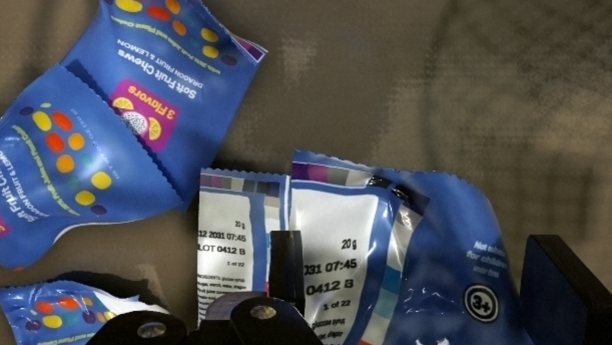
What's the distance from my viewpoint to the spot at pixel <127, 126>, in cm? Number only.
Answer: 25.8
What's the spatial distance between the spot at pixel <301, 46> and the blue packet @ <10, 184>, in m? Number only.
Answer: 0.116
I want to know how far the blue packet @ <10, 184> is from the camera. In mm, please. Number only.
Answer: 256
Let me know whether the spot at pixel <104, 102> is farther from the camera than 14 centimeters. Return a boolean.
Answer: True
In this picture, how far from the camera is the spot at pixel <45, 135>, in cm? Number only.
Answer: 25.6
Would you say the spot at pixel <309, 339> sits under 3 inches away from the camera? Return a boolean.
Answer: False
